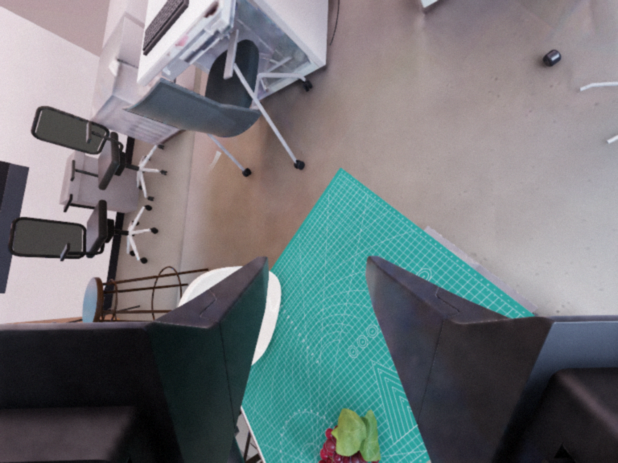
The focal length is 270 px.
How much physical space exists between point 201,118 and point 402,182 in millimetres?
1019

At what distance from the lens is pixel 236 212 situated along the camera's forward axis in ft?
6.627

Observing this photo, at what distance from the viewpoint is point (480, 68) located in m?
1.088

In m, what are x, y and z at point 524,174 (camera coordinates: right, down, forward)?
(0.772, -0.203, 0.953)

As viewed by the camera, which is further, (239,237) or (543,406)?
(239,237)

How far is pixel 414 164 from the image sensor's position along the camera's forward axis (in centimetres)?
121.0

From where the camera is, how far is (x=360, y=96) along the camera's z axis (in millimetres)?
1448

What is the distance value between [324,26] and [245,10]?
18.83 inches

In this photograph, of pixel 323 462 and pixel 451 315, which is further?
pixel 323 462

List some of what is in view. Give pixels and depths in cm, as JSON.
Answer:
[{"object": "chair", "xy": [228, 120], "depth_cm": 136.7}, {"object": "red grapes", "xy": [347, 444], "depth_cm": 40.6}]

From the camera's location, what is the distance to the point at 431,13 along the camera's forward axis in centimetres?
125.3

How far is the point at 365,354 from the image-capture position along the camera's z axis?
0.476 meters

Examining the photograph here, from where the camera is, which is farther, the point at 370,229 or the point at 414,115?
the point at 414,115

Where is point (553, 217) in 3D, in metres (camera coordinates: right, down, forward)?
(0.817, -0.047, 0.889)

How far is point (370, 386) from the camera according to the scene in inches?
18.23

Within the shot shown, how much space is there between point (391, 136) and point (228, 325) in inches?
54.86

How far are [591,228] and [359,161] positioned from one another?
2.984ft

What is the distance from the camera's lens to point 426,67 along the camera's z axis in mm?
1233
